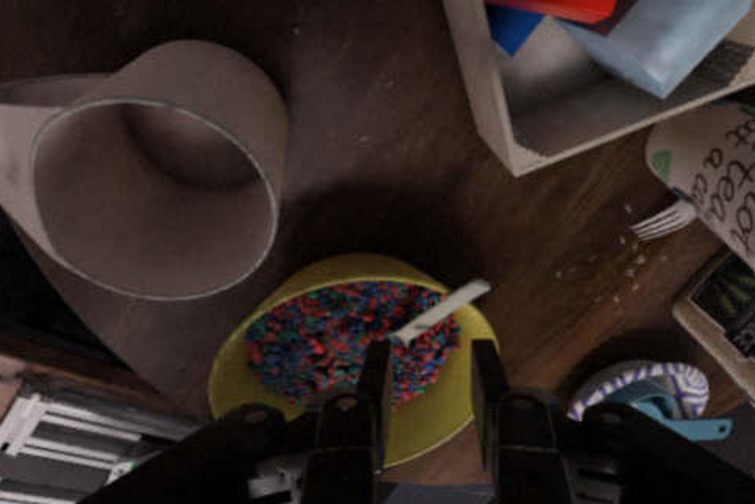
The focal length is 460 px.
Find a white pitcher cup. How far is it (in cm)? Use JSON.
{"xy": [109, 149], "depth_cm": 21.0}
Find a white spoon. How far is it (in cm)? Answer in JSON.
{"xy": [425, 323], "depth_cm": 27.9}
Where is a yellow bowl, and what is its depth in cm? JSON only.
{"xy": [236, 375], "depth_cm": 28.5}
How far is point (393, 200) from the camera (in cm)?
29.5
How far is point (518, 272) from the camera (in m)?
0.350
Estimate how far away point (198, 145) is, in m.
0.242
